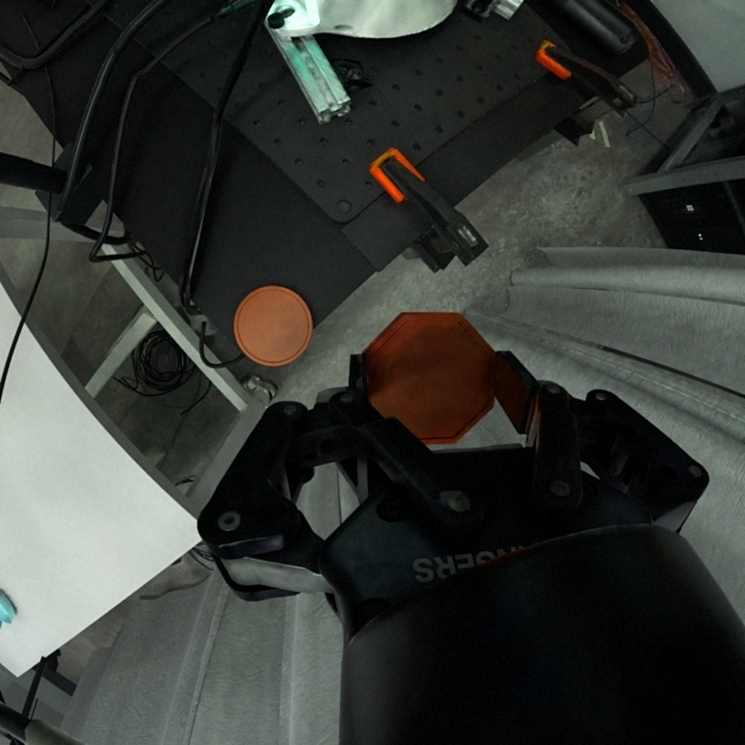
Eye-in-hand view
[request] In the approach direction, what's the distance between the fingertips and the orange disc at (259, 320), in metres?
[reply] Approximately 0.127 m.
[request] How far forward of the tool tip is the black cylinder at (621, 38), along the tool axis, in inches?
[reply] 6.7 in.
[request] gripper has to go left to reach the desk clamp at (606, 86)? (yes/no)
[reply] No.
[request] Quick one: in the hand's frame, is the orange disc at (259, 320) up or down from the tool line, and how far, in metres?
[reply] The gripper should go 0.016 m down.
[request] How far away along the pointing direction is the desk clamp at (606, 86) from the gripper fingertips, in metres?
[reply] That'd be 0.148 m.
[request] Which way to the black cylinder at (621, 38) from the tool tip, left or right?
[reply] Right, no doubt.
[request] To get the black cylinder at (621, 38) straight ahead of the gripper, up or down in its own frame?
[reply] Move up.
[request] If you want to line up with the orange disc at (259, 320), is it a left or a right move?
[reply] My answer: left.
